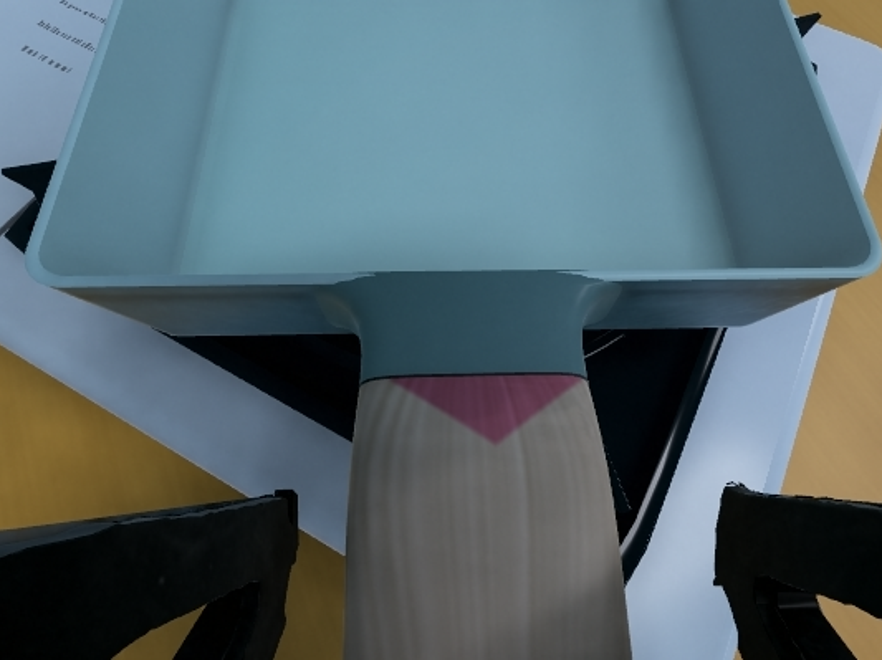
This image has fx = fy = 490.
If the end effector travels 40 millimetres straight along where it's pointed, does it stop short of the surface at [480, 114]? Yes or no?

Yes

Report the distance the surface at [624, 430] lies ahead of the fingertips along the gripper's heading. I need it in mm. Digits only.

69

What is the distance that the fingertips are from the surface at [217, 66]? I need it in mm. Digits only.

154

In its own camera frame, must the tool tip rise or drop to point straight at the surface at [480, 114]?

up

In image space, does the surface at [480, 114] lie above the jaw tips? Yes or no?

Yes

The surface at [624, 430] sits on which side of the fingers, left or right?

right

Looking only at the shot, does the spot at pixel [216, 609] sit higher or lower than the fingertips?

Lower

